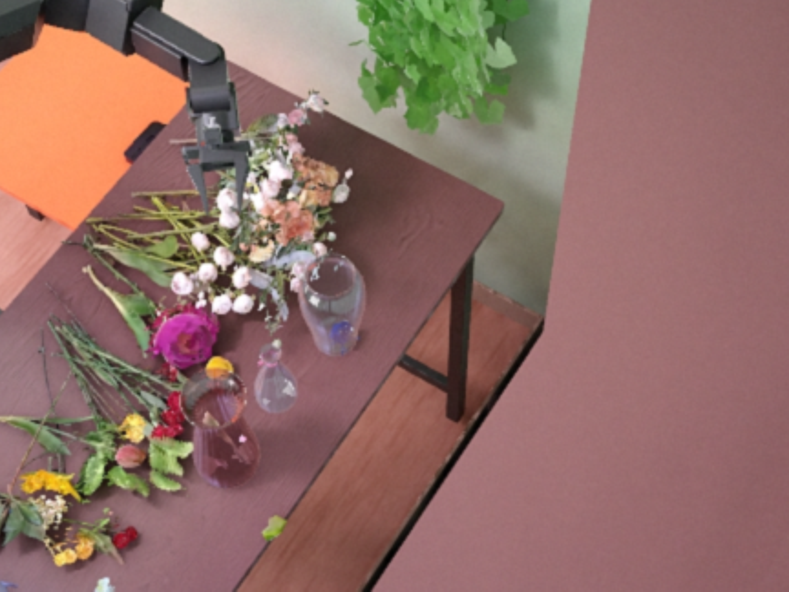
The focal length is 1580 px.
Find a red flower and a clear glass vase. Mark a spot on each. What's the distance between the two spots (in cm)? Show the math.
Red flower: at (105, 539), depth: about 239.2 cm
Clear glass vase: at (338, 278), depth: about 251.9 cm
Difference in the image plane: about 52.6 cm
Depth difference = 251.9 - 239.2 = 12.7 cm
Straight-line distance = sqrt(difference in the image plane^2 + depth difference^2) = sqrt(52.6^2 + 12.7^2) = 54.1 cm
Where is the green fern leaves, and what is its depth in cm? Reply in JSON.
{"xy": [95, 465], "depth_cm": 245.0}
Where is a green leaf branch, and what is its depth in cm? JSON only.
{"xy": [35, 514], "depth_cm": 236.9}
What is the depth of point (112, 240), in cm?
268.6
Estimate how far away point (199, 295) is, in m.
2.549
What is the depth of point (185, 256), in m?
2.676
